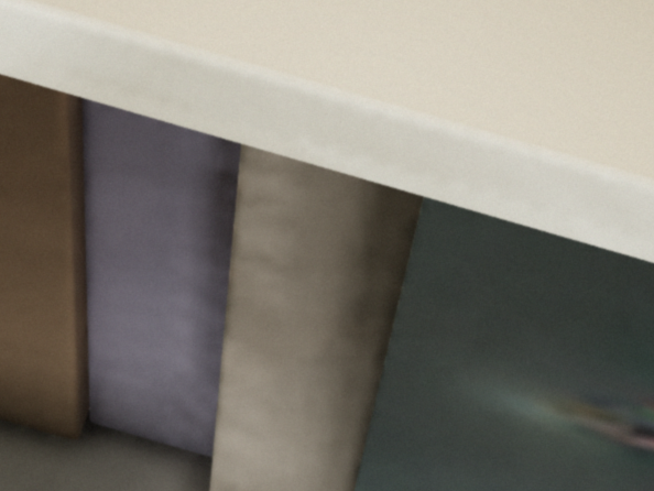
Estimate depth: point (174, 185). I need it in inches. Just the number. 20.1
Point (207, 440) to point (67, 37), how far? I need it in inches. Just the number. 13.8
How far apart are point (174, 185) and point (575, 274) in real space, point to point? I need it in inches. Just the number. 4.2
